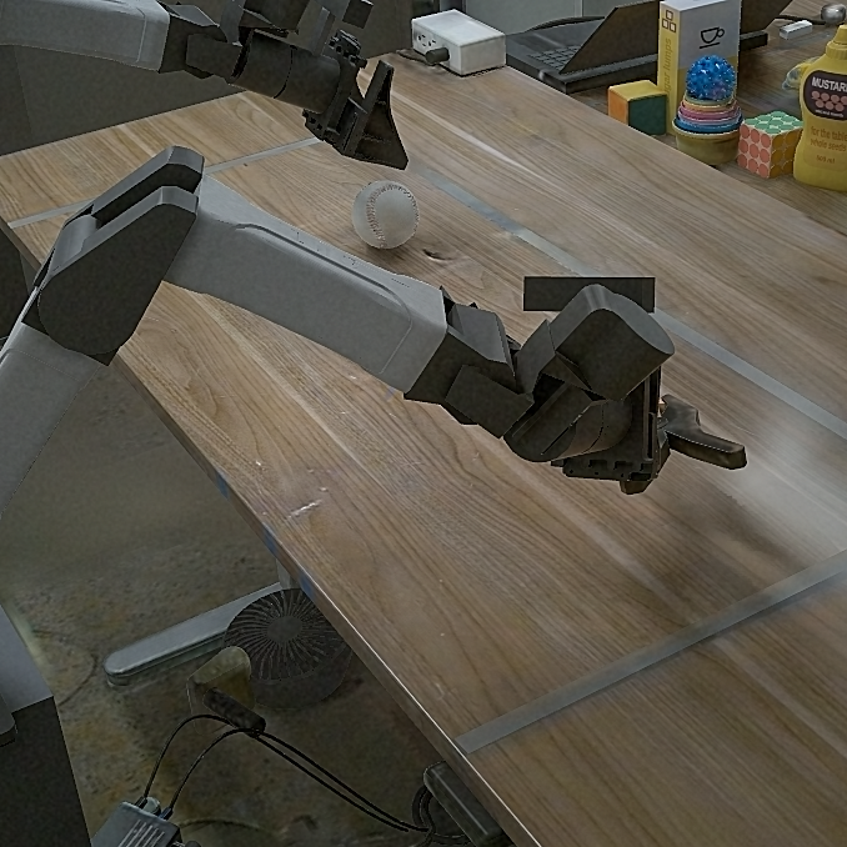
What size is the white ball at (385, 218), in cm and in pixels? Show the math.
Physical span ≈ 7.3 cm
Opposite edges: (385, 179), (385, 248)
Span in pixels = 248 − 179 = 69 px
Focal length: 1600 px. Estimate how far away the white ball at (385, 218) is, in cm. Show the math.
Distance from the camera = focal length × physical span ÷ span in pixels = 1600 × 7.3 ÷ 69 = 169.3 cm
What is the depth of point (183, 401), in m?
1.523
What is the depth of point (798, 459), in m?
1.351
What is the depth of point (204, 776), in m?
2.329
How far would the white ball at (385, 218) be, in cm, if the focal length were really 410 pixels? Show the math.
Distance from the camera = focal length × physical span ÷ span in pixels = 410 × 7.3 ÷ 69 = 43.4 cm
